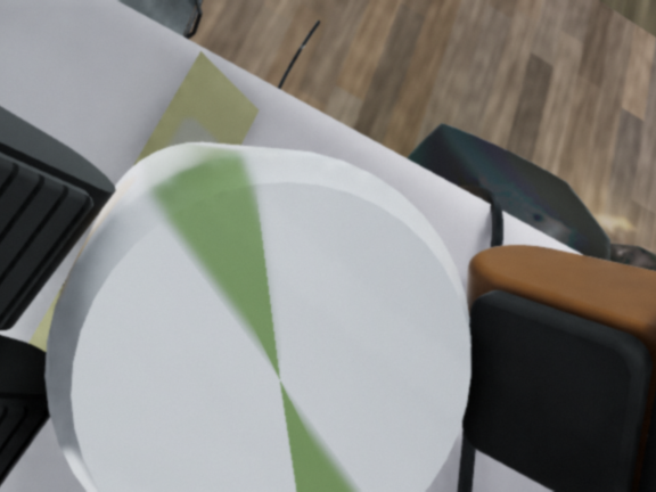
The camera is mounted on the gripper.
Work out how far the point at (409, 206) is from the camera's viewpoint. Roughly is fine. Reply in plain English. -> Looks like 9 cm.
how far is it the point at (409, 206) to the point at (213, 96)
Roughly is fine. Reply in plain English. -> Roughly 26 cm in a straight line.
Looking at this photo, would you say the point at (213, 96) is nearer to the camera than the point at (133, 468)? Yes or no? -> No.
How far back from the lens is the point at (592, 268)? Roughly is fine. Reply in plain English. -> The depth is 9 cm.
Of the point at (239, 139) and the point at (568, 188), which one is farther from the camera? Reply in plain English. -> Looks like the point at (568, 188).
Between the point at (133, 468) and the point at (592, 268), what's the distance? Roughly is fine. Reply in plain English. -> I get 6 cm.
